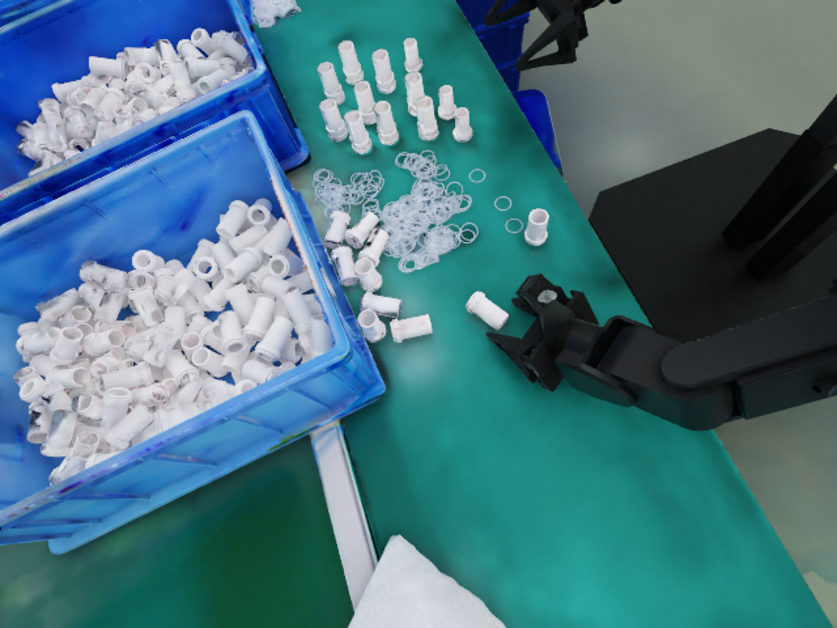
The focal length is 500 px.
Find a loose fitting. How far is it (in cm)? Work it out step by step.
Location: (229, 325)
Edge pixels: (228, 311), (236, 354)
Span in the image = √((236 − 228)² + (354 − 311)²) = 44 px
True span ≈ 5.5 cm
Distance from the camera = focal length × true span ÷ span in the image = 500 × 5.5 ÷ 44 = 62.5 cm
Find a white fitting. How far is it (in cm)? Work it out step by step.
Location: (489, 317)
Edge pixels: (470, 297), (503, 325)
Span in the image = √((503 − 470)² + (325 − 297)²) = 43 px
True span ≈ 5.6 cm
Distance from the camera = focal length × true span ÷ span in the image = 500 × 5.6 ÷ 43 = 65.1 cm
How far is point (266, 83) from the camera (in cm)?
64.8
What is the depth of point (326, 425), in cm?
62.2
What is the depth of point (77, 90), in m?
0.797
